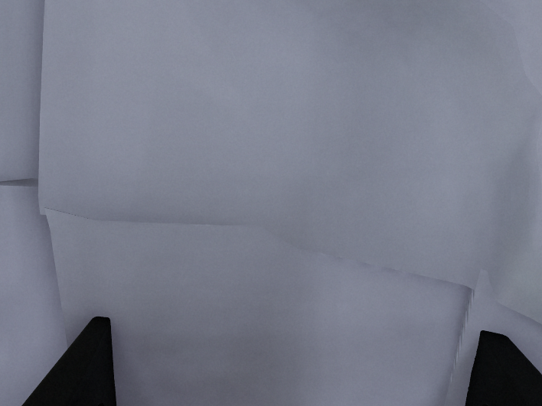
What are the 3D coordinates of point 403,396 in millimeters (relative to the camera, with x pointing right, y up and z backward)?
(24, -36, -105)

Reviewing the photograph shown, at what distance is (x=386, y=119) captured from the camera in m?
0.089

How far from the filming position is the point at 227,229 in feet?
0.314

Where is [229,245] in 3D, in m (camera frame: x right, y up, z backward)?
(-0.007, -0.007, -0.097)

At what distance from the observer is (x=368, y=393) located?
104mm

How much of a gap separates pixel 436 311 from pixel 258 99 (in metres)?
0.048

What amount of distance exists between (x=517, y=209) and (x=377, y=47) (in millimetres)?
32

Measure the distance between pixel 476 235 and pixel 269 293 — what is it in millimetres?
36

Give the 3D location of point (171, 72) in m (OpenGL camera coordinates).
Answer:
(-0.015, 0.020, -0.089)

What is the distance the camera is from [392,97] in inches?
3.44

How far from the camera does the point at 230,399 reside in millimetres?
104

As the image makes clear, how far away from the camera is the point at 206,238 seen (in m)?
0.096

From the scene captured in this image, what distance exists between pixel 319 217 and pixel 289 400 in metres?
0.036

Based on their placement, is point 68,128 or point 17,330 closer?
point 68,128

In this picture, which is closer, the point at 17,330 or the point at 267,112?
the point at 267,112

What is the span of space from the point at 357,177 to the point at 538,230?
28 mm

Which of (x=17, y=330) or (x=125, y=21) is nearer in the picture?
(x=125, y=21)

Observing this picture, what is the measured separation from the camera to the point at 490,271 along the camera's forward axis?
0.303 ft

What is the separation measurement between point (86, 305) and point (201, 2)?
2.16 inches

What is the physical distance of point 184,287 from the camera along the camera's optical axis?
0.323 ft

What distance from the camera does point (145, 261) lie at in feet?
0.319
